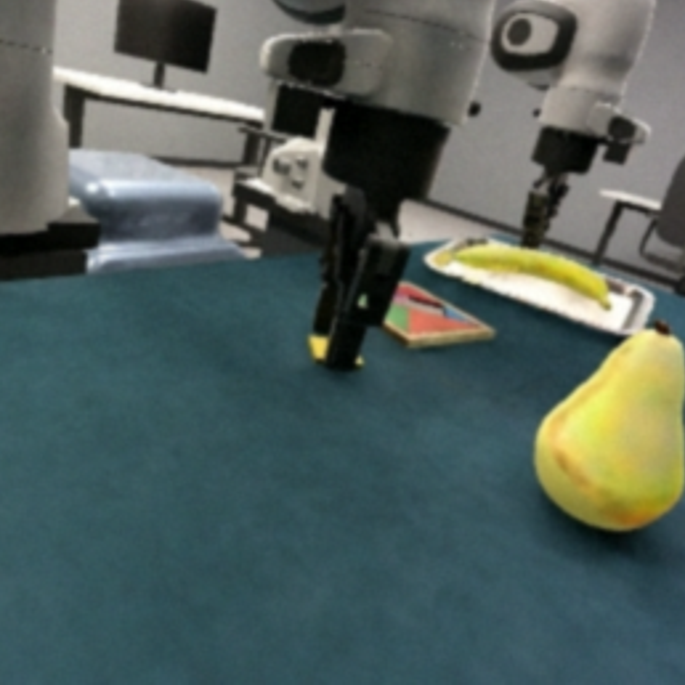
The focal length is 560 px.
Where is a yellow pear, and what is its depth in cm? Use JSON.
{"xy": [617, 465], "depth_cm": 26.3}
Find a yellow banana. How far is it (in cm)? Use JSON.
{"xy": [574, 274], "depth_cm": 69.9}
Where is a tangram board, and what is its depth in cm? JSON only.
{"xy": [391, 333], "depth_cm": 47.2}
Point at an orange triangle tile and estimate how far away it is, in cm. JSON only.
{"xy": [442, 325], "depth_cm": 50.7}
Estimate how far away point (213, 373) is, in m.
0.351
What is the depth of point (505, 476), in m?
0.318
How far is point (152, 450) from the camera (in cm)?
26.9
